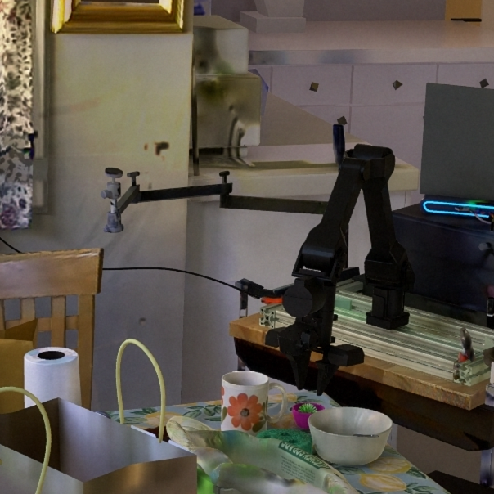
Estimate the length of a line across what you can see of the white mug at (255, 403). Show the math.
Physical size: about 12.0 cm
Edge pixels: (221, 403), (287, 404)
Apparent size = sqrt((287 - 221)^2 + (404 - 403)^2) = 66 px
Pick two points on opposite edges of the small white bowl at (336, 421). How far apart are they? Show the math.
Physical size: about 13.1 cm
Edge pixels: (311, 436), (388, 436)
Apparent size = 388 - 311 = 77 px
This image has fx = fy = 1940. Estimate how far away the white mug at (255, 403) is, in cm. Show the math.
Depth = focal length * physical size / apparent size = 1940 * 12.0 / 66 = 352.7 cm
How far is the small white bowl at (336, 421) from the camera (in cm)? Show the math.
Depth = focal length * physical size / apparent size = 1940 * 13.1 / 77 = 330.1 cm
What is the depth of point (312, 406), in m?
3.493
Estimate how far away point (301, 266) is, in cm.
343.6
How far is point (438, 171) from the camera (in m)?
4.019
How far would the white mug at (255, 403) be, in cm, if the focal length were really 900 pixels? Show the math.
Depth = focal length * physical size / apparent size = 900 * 12.0 / 66 = 163.6 cm
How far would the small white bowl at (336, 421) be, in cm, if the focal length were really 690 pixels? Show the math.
Depth = focal length * physical size / apparent size = 690 * 13.1 / 77 = 117.4 cm
